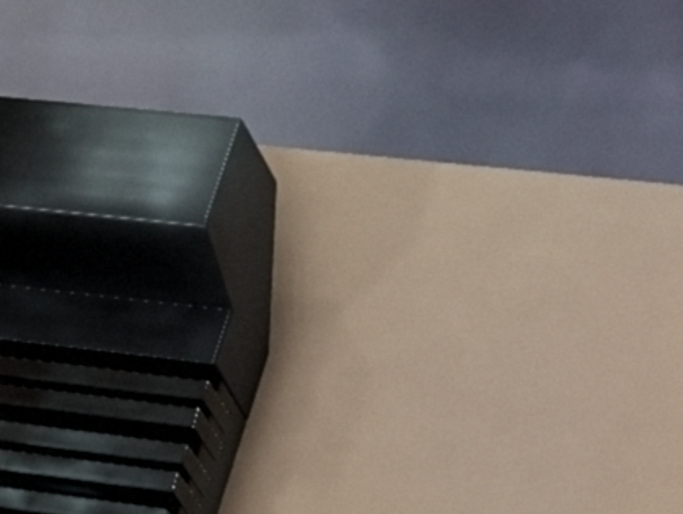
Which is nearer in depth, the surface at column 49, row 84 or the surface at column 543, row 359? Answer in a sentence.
The surface at column 543, row 359 is closer.

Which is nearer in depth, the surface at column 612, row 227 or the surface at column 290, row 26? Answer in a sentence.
The surface at column 612, row 227 is closer.

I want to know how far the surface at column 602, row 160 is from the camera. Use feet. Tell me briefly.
6.6 ft or so.

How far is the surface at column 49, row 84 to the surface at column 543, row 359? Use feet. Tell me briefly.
Around 4.3 ft.

